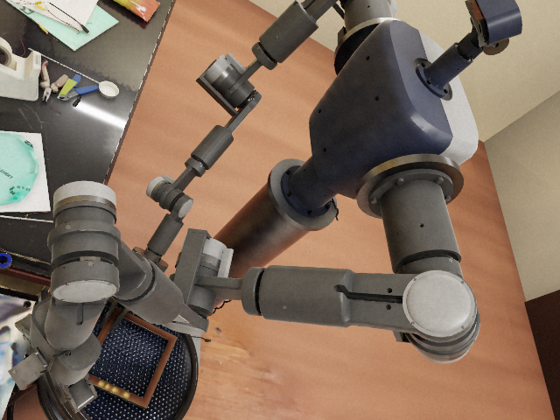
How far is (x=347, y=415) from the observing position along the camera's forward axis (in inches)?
89.59

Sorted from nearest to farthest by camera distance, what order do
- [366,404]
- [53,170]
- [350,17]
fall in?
[350,17], [53,170], [366,404]

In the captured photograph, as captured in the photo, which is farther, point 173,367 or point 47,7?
point 47,7

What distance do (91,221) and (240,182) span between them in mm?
2247

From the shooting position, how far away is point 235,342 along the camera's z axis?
2.14 meters

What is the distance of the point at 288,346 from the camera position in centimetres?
228.2

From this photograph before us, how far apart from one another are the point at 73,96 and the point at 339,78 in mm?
697

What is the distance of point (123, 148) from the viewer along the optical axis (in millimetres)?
2328

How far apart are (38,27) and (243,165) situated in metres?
1.59

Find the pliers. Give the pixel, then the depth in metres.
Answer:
(60, 82), 1.138 metres

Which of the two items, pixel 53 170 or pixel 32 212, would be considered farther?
pixel 53 170

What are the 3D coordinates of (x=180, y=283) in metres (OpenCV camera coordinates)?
(-0.148, 0.111, 0.675)

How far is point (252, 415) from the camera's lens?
2016 mm

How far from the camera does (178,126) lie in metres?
2.59

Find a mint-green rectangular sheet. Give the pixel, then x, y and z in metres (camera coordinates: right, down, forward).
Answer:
[96, 28], at (-0.529, -0.524, 1.302)

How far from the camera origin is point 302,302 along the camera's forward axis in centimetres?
62.0

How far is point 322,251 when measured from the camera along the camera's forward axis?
2726 millimetres

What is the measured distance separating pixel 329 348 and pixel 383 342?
0.41m

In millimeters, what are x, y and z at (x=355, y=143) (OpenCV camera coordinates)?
(129, -114, 767)
